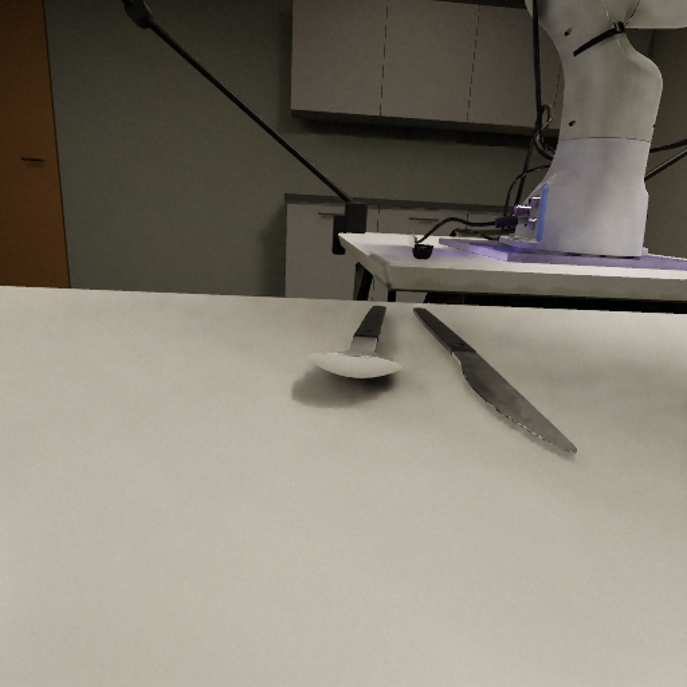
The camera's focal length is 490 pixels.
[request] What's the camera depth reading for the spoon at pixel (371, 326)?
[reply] around 27.7 cm
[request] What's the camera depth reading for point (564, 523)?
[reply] around 11.9 cm
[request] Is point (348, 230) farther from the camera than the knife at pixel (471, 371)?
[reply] yes
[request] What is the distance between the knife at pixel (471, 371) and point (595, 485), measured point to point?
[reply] around 9.1 cm
